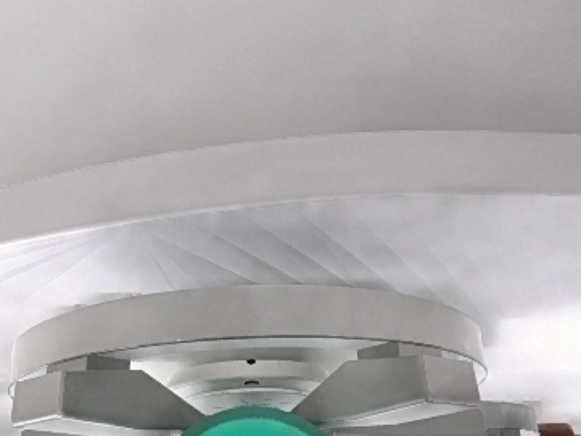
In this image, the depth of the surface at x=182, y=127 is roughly 207 mm.
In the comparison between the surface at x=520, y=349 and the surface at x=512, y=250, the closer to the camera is the surface at x=512, y=250.
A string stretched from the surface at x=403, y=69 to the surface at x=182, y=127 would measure 74 mm.
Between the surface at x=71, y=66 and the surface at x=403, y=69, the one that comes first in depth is the surface at x=403, y=69.
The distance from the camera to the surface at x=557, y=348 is 192 mm.
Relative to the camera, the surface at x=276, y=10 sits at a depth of 210 mm.
